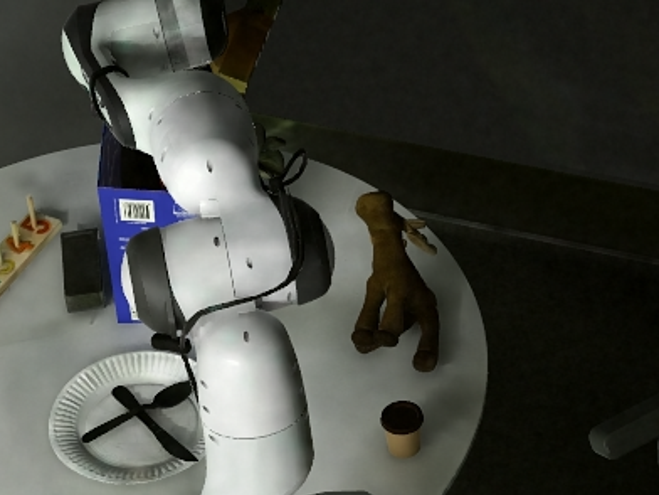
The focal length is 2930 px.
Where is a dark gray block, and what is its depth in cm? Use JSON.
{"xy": [88, 258], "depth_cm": 380.9}
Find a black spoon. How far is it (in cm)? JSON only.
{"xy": [165, 398], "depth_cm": 364.6}
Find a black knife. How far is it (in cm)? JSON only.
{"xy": [165, 438], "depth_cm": 358.2}
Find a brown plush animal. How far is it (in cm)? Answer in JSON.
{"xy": [392, 282], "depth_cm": 363.5}
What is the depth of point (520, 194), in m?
5.452
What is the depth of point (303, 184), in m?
3.921
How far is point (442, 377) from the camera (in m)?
3.636
